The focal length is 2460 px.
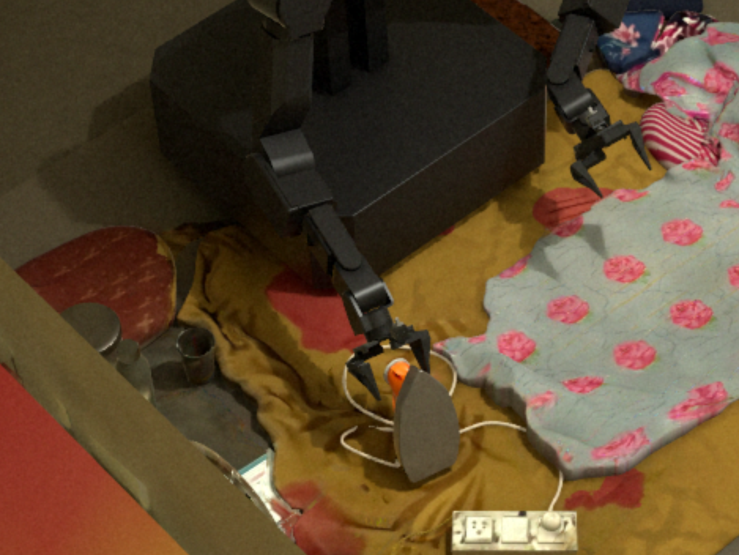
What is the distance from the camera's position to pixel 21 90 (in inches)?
201.75

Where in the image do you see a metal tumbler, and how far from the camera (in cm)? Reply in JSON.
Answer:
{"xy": [194, 357], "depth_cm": 451.3}

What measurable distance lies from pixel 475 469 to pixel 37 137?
1232mm

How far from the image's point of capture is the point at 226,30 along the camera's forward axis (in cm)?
486.6

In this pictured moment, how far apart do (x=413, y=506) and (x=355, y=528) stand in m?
0.114

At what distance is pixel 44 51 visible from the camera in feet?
17.052

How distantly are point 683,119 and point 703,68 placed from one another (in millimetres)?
109

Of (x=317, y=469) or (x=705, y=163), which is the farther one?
(x=705, y=163)

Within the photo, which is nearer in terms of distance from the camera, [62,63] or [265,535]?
[265,535]

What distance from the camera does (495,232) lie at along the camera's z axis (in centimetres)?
479.9

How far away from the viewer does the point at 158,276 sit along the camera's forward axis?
471.8cm

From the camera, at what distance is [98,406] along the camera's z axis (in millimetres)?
4299

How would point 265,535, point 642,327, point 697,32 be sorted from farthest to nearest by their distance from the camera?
1. point 697,32
2. point 642,327
3. point 265,535

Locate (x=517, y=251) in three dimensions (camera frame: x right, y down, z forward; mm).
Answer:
(287, -50, 4765)

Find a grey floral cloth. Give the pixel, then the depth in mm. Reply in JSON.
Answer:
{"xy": [602, 338], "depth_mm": 4612}

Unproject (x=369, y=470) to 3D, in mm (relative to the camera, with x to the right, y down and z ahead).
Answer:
(0, 348, 4434)

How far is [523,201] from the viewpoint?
4.849 m

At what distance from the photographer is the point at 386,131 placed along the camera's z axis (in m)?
4.666

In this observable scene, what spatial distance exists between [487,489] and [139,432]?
647mm
